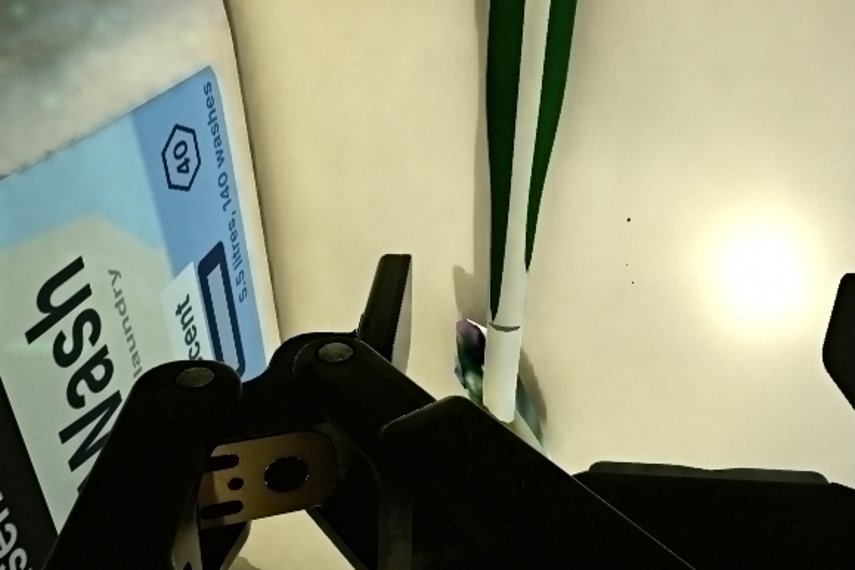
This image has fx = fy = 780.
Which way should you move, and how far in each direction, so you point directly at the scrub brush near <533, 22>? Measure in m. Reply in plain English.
0.014 metres to the left and 0.044 metres up, then it's aligned.

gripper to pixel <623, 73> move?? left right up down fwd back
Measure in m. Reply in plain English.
Estimate: 0.017 metres to the right, 0.024 metres up and 0.098 metres forward.

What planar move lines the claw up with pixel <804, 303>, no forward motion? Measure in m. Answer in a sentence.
Move 0.085 metres to the right and 0.056 metres down.

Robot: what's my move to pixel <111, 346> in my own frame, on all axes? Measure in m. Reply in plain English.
To get to pixel <111, 346>: 0.125 metres to the left, 0.032 metres down and 0.021 metres forward.

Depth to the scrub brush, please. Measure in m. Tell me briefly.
Roughly 0.214 metres.

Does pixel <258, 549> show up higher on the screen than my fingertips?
No.

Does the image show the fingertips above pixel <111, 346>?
Yes.

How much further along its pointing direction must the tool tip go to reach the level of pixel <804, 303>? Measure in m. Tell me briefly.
Approximately 0.090 metres.

